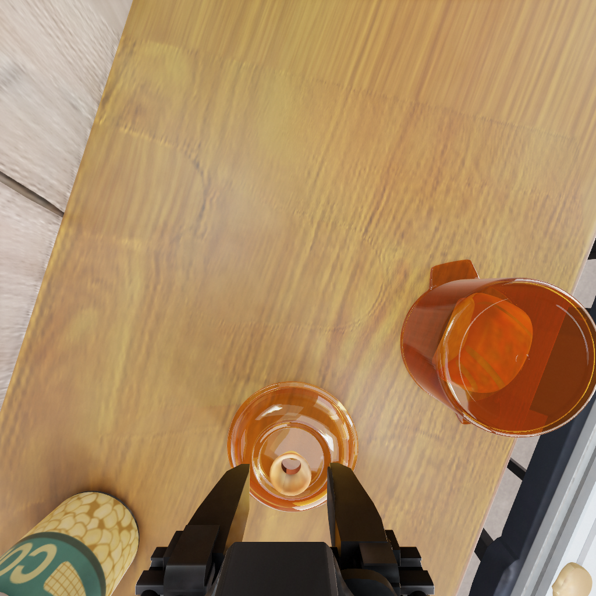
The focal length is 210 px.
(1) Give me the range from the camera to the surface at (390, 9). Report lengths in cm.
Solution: Approx. 14.0 centimetres
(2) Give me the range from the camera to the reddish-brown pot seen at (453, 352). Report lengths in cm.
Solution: Approx. 10.5 centimetres
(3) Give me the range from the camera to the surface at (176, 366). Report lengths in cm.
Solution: Approx. 14.8 centimetres
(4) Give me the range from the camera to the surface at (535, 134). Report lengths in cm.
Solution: Approx. 14.0 centimetres
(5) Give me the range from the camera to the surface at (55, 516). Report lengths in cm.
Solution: Approx. 13.3 centimetres
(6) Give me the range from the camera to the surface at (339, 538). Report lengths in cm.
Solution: Approx. 7.9 centimetres
